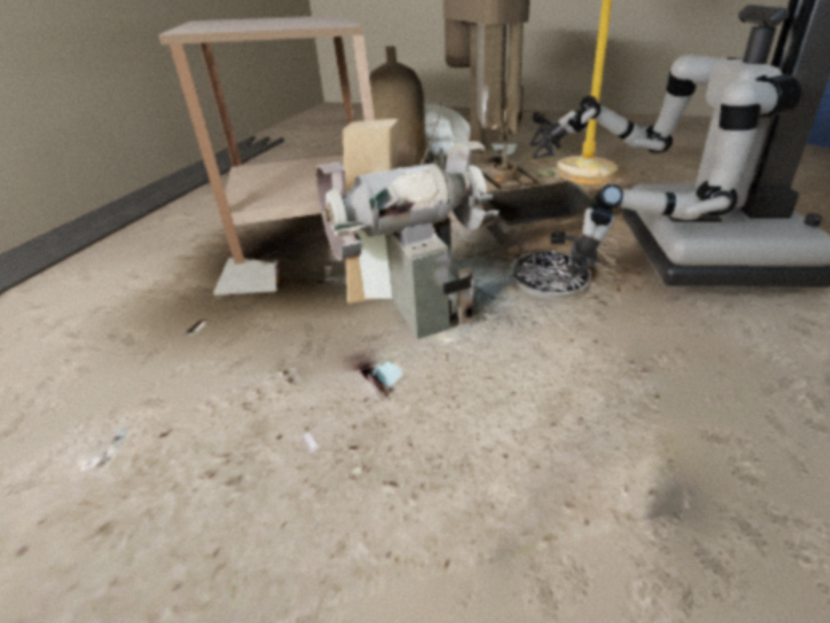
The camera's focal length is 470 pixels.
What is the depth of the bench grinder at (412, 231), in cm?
127.7
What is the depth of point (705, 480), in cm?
92.1
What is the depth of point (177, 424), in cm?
106.4
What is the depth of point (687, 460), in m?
0.962
